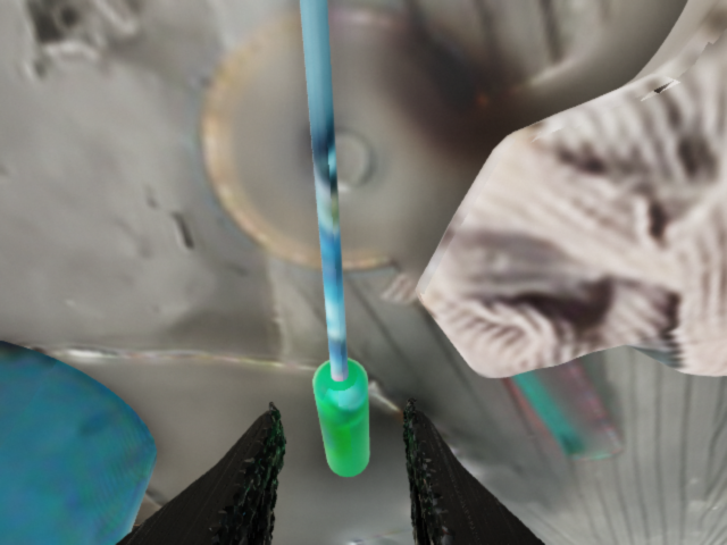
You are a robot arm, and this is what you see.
**Question:** What's the range from the camera to pixel 518,174 (millimeters)? Number only.
**Answer:** 82

**Question:** What's the spatial distance between pixel 696,109 and pixel 414,474 (millimeters)? Number only.
**Answer:** 106

**Question:** please estimate depth for pixel 38,505
Measure in millimeters. Number only.
**Answer:** 131

**Question:** Who's closer to the camera, pixel 414,474 or pixel 696,109?
**Answer:** pixel 696,109

